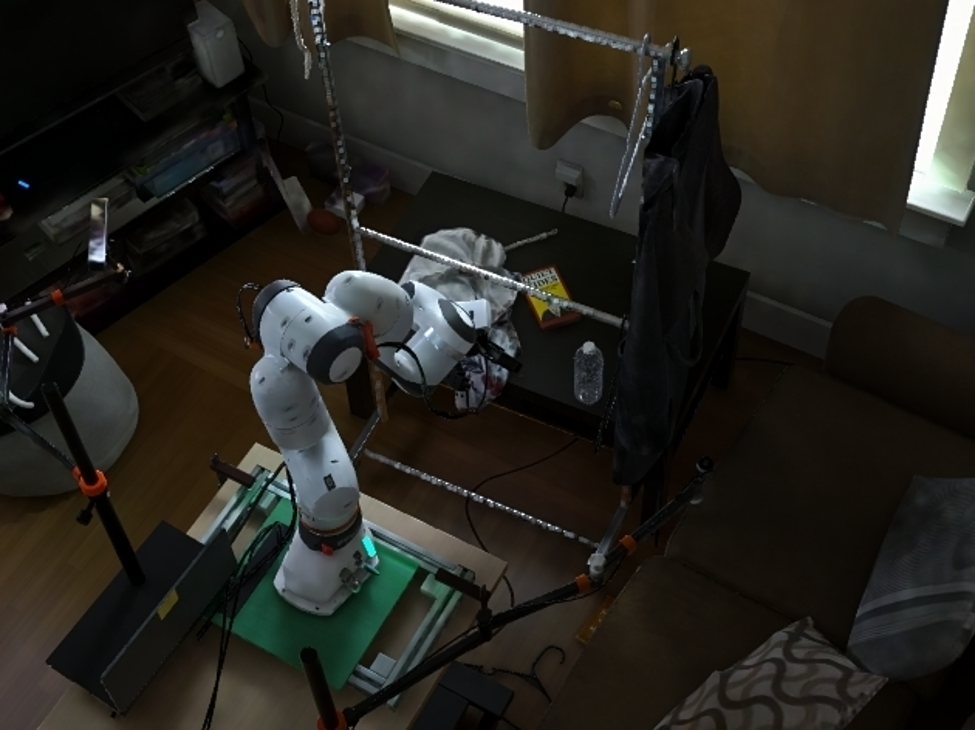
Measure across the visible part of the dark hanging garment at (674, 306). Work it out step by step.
Actual size ≈ 77.6 cm
Edge pixels: (653, 463), (708, 65)
Apparent size = √((708 - 653)² + (463 - 65)²) = 402 px
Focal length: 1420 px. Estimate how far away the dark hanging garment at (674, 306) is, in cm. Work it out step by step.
Distance from the camera = focal length × actual size / apparent size = 1420 × 77.6 / 402 = 274.1 cm
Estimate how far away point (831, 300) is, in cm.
378.0
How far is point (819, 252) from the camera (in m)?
3.675
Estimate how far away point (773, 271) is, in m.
3.827
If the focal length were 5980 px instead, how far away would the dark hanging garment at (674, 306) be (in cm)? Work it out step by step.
Distance from the camera = focal length × actual size / apparent size = 5980 × 77.6 / 402 = 1154.3 cm
